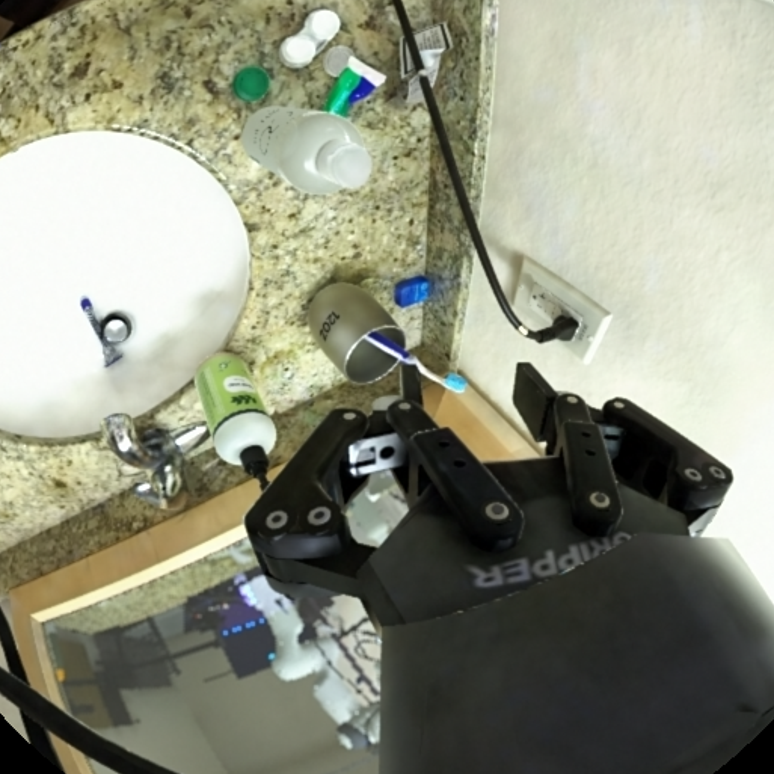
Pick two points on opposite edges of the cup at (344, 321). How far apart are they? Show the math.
Real size: about 12.2 cm
Endpoints: (318, 292), (390, 370)
Size in pixels = sqrt((390 - 318)^2 + (370 - 292)^2) = 106 px
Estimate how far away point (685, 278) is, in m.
0.214
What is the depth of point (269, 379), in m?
0.468
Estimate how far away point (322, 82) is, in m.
0.264
